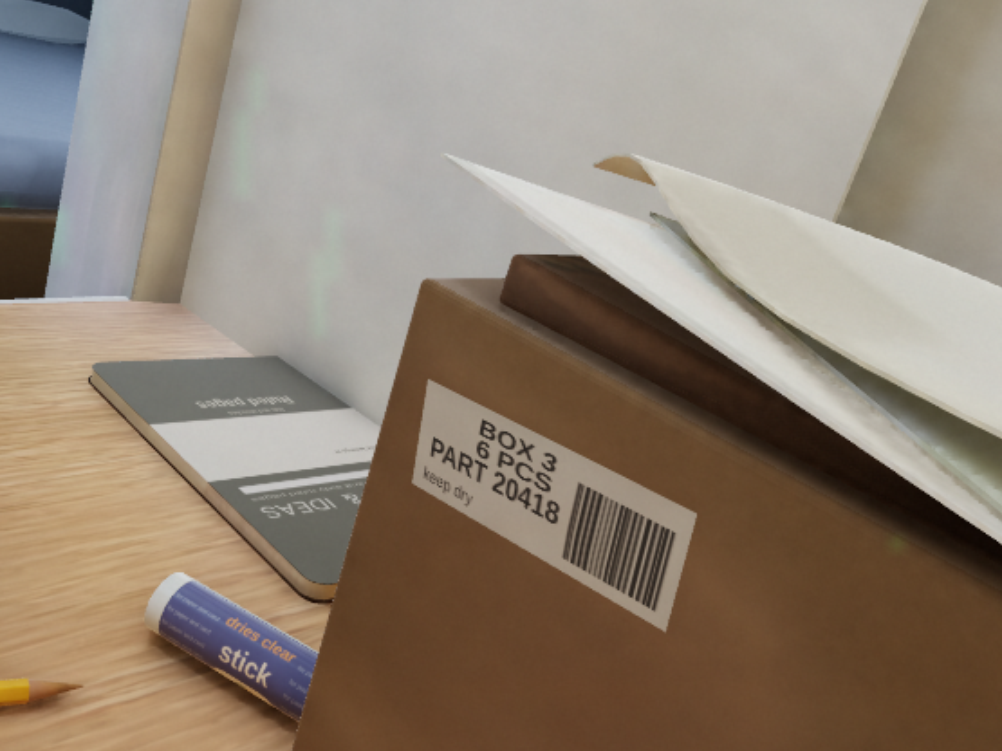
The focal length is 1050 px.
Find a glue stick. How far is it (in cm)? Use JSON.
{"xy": [186, 627], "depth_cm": 35.2}
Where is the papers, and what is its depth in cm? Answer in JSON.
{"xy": [890, 389], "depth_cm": 20.3}
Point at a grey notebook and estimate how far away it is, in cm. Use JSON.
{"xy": [300, 448], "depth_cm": 51.7}
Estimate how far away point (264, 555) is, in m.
0.43
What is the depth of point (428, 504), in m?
0.25
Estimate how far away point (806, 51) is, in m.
0.40
